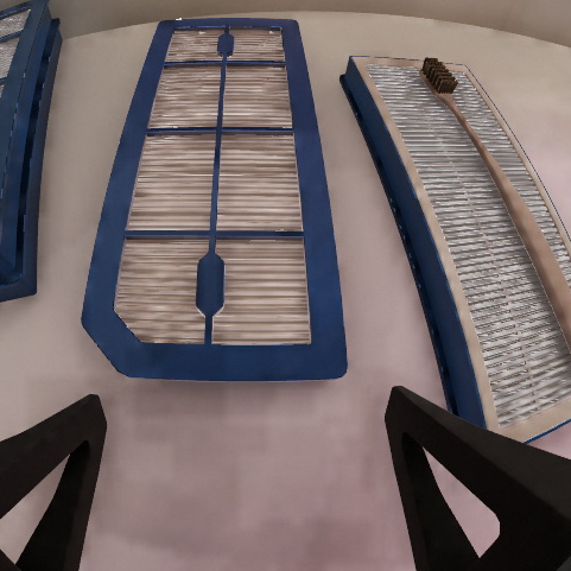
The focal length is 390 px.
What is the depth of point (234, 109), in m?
0.171
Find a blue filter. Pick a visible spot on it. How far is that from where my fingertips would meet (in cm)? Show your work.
Where the fingertips would meet: pixel (244, 412), depth: about 10.7 cm
Blue filter: pixel (201, 153), depth: about 15.8 cm
Forward = object depth - fingertip depth = 15.8 - 10.7 = 5.1 cm
Right of the fingertips: about -1.9 cm
Down from the fingertips: about -8.8 cm
Total distance = sqrt(forward^2 + right^2 + down^2) = sqrt(5.1^2 + (-1.9)^2 + (-8.8)^2) = 10.3 cm
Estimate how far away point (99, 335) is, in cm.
11.5
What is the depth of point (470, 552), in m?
0.066
